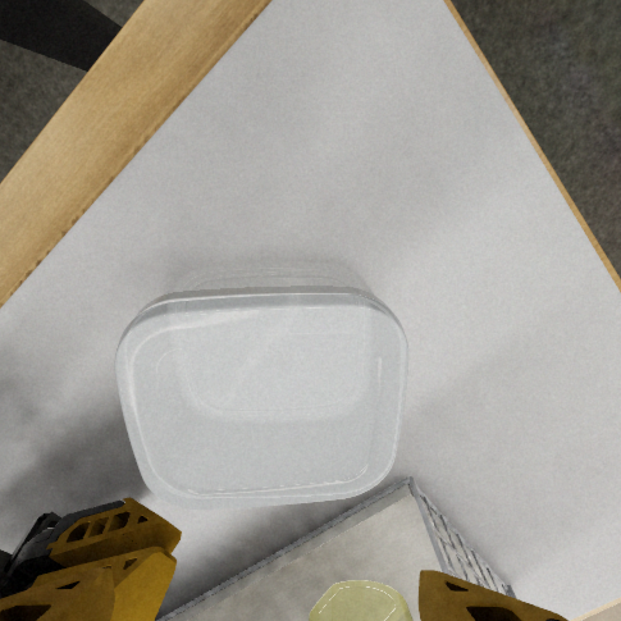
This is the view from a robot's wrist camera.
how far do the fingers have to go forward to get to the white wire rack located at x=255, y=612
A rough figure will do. 17 cm.
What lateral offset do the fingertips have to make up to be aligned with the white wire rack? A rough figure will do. Left 2 cm.
